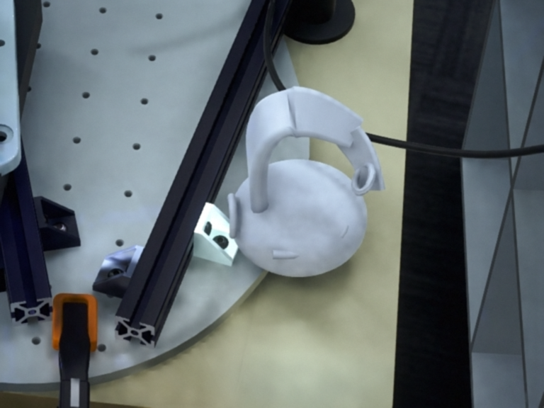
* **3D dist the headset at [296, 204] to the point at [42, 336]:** 17.5 centimeters
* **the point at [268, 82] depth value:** 122.4 centimeters
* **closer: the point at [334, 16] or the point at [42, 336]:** the point at [42, 336]
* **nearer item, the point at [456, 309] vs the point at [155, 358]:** the point at [155, 358]
